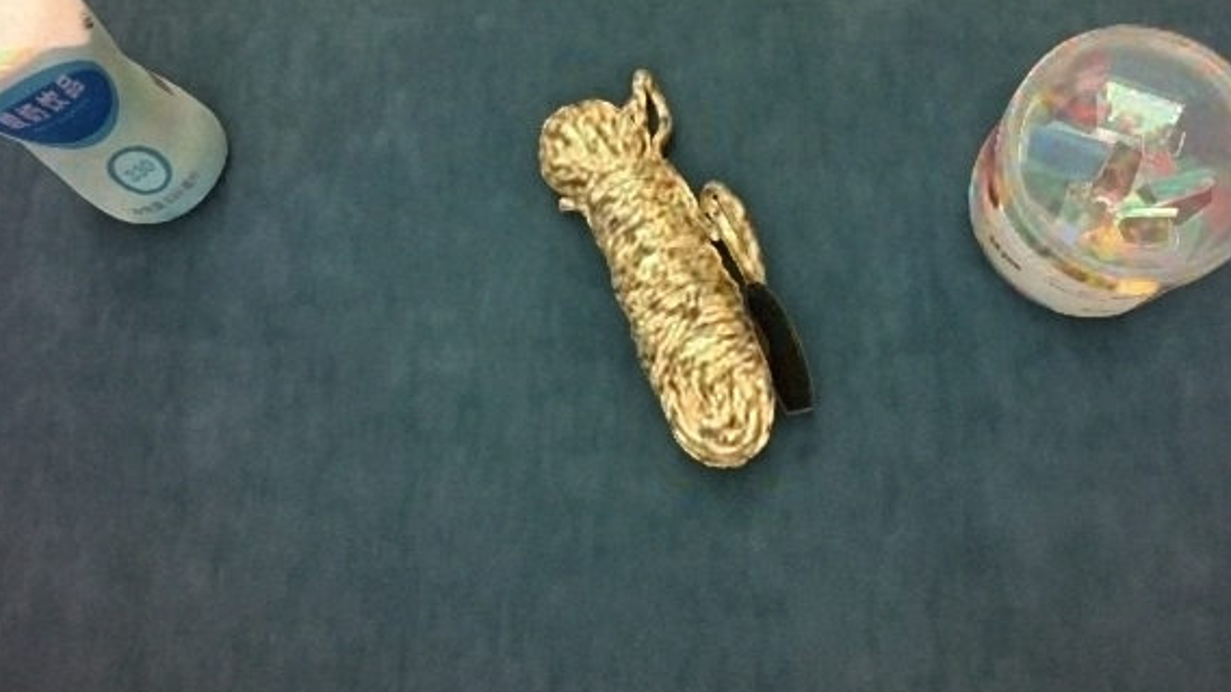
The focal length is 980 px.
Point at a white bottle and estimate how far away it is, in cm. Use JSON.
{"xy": [11, 31], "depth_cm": 33.2}
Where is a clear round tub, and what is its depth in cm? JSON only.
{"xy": [1011, 265], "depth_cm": 40.6}
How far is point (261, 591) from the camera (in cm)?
40.9
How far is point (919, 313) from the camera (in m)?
0.42
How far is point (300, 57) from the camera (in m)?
0.48
